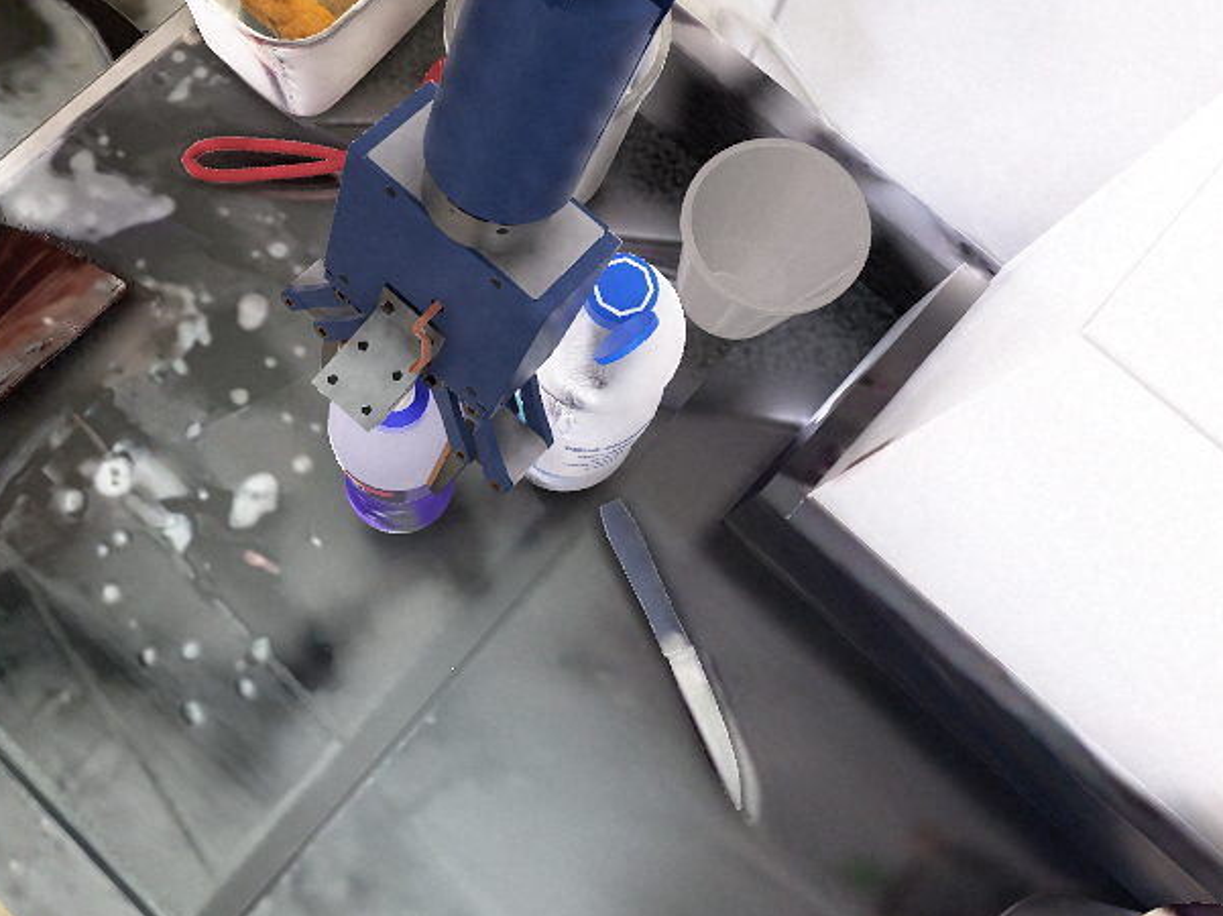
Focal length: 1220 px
Query: What's the z-distance of the grey plastic container @ (760, 233) from the camera? Report lengths in millimeters.
Result: around 731 millimeters
Query: Depth of the red squeegee from the viewer? Report lengths in millimeters.
Result: around 770 millimeters
Query: Can you estimate how wide the grey plastic container @ (760, 233) actually is? Report lengths in millimeters.
Result: around 99 millimeters
Query: Depth to the small knife, please. Report lengths in millimeters.
Result: around 682 millimeters
Query: what is distance of the brown bristle brush to the camera
Report lengths in millimeters.
Result: around 716 millimeters
